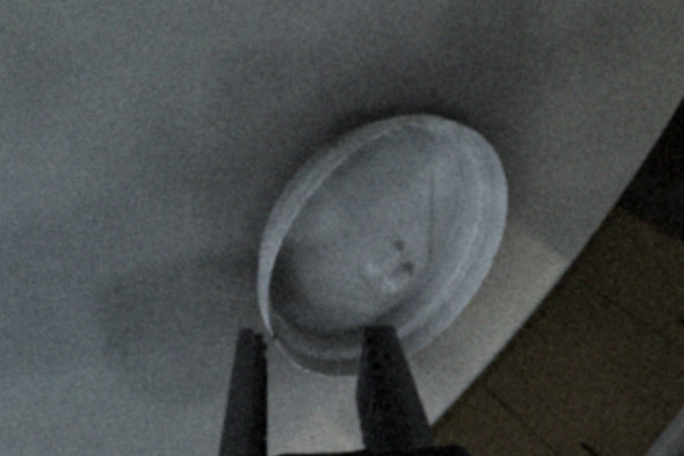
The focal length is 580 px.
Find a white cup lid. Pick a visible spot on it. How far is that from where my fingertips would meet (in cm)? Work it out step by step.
Where the fingertips would meet: at (315, 365), depth ≈ 13.3 cm
White cup lid: at (420, 235), depth ≈ 20.1 cm
Forward = object depth − fingertip depth = 20.1 − 13.3 = 6.8 cm
Right of the fingertips ≈ 4.2 cm
Down from the fingertips ≈ -2.1 cm
Total distance = √(forward² + right² + down²) = √(6.8² + 4.2² + (-2.1)²) = 8.3 cm
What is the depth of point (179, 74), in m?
0.144
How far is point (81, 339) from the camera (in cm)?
15.9
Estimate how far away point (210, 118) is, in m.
0.152
